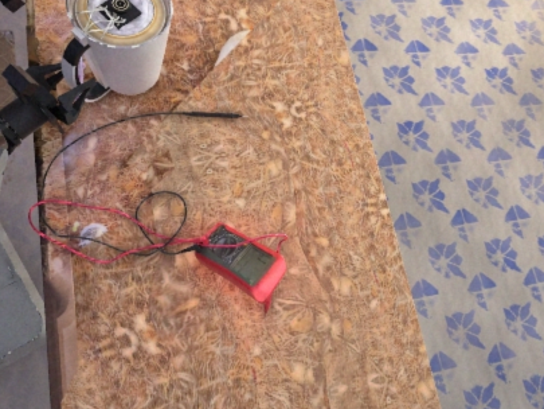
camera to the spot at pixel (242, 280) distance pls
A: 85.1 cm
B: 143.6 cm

A: 85.1 cm

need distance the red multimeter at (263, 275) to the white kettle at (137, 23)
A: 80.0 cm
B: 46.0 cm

B: 46.0 cm

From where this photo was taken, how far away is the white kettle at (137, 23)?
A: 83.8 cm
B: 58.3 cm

A: 83.8 cm

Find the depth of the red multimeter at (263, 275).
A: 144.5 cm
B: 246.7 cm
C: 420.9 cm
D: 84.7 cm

D: 84.7 cm

